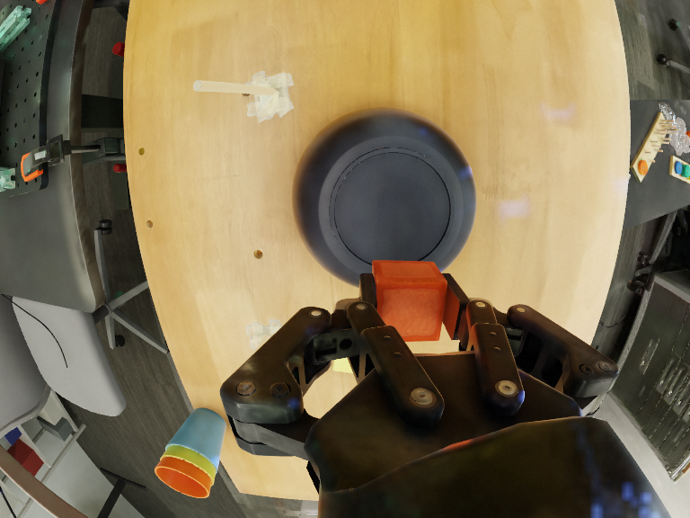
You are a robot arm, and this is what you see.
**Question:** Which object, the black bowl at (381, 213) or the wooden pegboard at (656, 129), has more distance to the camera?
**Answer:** The wooden pegboard

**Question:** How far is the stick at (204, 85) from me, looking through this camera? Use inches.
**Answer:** 6.2 in

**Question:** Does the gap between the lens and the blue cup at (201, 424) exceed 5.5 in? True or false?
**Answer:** True

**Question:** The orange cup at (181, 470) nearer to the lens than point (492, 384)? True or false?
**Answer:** False

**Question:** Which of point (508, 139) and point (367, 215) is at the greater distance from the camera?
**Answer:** Point (508, 139)

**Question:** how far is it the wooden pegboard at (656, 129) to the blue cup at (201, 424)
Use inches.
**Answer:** 43.9 in

